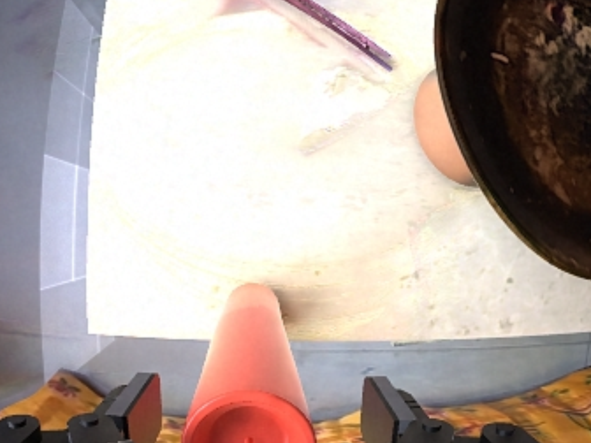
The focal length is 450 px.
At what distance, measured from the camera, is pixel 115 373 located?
0.78 metres

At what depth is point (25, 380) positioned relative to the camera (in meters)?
0.76

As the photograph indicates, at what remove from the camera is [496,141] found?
188 mm

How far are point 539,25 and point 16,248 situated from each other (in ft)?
2.92

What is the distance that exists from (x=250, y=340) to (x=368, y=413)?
0.05 metres

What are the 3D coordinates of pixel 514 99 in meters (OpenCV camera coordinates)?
(0.106, -0.060, 0.196)

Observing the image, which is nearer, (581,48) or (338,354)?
(581,48)

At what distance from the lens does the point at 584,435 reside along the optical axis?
59.9cm

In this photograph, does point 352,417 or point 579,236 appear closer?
point 579,236

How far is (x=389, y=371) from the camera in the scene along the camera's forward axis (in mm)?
824

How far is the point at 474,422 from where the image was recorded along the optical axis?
2.239 feet

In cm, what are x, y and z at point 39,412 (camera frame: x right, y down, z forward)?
(-41.4, 30.5, 60.0)

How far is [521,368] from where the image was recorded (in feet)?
2.79

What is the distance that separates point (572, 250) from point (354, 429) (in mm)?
616

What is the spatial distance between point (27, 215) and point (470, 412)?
36.33 inches

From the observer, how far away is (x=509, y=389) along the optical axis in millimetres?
848
